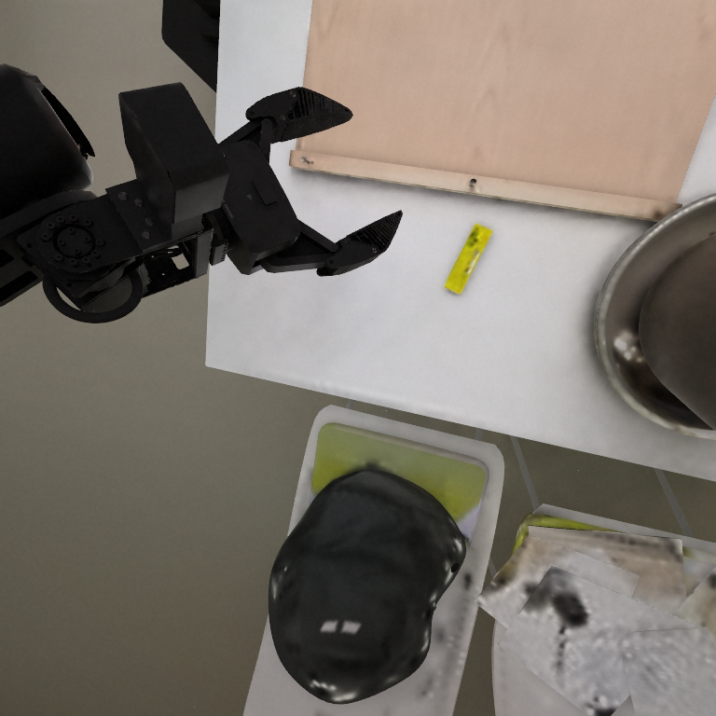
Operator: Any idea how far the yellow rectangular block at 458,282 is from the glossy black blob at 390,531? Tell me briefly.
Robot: approx 55 cm
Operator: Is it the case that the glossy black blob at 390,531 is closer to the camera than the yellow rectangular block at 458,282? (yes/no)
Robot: no
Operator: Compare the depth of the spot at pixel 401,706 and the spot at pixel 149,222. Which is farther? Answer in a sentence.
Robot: The spot at pixel 401,706 lies farther out.
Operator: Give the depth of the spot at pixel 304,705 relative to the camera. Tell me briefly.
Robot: Estimated at 79 cm.
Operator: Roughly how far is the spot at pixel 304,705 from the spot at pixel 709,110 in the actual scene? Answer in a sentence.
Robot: The distance is about 113 cm.
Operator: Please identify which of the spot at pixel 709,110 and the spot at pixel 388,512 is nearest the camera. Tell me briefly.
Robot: Looks like the spot at pixel 709,110.
